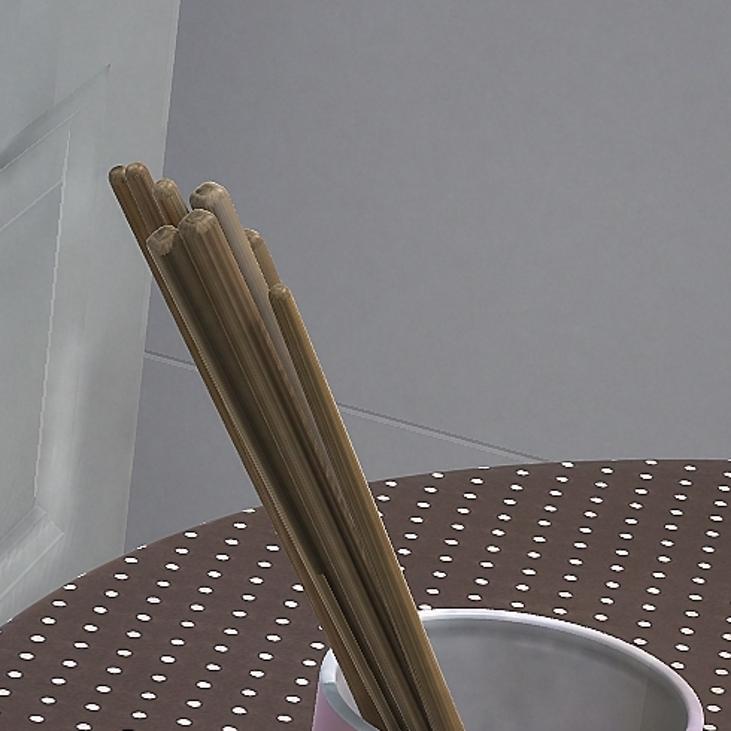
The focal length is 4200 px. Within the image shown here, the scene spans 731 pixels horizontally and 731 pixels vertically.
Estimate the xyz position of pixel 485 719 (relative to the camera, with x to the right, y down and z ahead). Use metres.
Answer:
(0.027, 0.080, 0.944)

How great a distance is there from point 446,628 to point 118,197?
164 millimetres

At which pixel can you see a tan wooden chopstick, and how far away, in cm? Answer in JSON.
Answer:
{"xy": [337, 455], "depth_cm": 81.8}

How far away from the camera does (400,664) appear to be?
0.856m

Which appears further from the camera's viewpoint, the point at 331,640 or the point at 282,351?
the point at 331,640

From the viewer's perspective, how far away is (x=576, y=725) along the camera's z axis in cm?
93.9

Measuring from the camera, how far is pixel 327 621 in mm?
868

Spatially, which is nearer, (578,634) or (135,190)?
(135,190)

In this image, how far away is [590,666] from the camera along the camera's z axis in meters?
0.932

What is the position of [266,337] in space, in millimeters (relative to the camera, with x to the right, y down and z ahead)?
(-19, -5, 804)

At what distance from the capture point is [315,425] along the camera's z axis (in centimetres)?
82.6

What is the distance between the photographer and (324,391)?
80.9 cm

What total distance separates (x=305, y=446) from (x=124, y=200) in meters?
0.059

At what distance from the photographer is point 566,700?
0.938 meters

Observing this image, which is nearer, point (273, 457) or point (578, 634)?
point (273, 457)

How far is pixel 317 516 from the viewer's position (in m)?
0.831

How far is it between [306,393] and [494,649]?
0.146 metres
